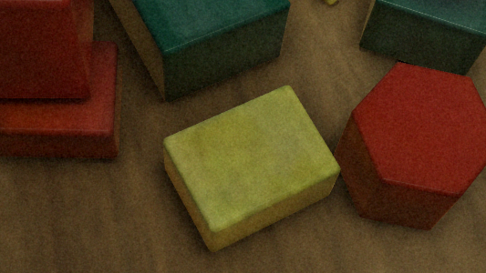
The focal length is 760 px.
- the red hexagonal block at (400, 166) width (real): 46 millimetres
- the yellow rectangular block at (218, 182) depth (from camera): 188 millimetres
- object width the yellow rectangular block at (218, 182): 40 millimetres
